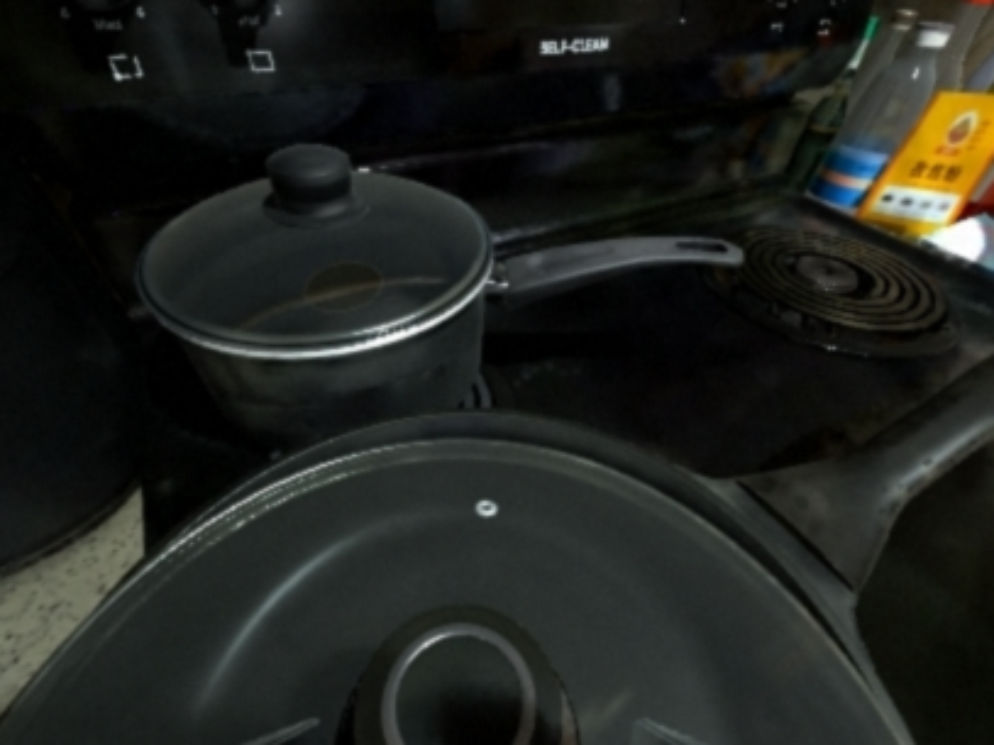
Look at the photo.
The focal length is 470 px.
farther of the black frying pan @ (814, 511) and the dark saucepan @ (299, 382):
The dark saucepan.
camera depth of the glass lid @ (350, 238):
0.240 m.
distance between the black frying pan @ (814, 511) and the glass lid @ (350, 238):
0.246 m.
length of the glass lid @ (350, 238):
0.190 m.
